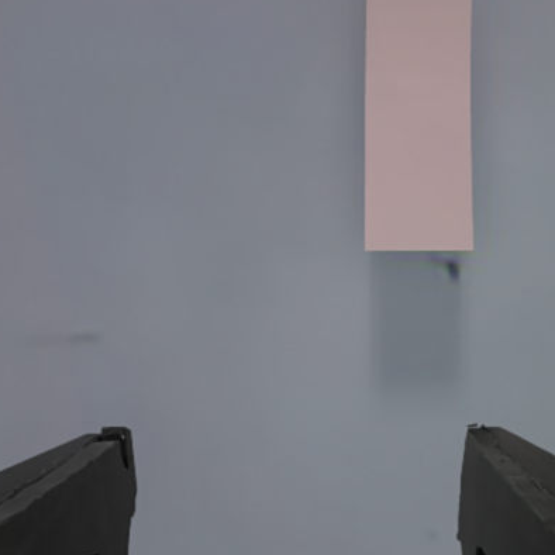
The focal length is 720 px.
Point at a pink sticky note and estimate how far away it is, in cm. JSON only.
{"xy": [397, 14], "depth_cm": 13.3}
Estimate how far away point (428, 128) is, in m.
0.13
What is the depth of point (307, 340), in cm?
16.4
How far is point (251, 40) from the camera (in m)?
0.14
